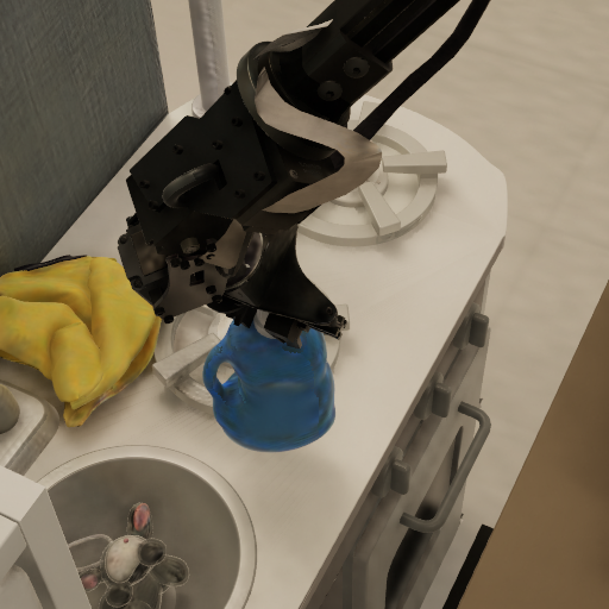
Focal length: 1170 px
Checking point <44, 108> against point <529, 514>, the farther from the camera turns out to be point <44, 108>.
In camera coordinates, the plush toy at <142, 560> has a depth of 716mm.
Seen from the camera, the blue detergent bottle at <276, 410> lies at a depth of 674mm.
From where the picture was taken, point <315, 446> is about 755mm away.
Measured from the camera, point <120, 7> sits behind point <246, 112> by 412mm.
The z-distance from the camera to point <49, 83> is 793mm.
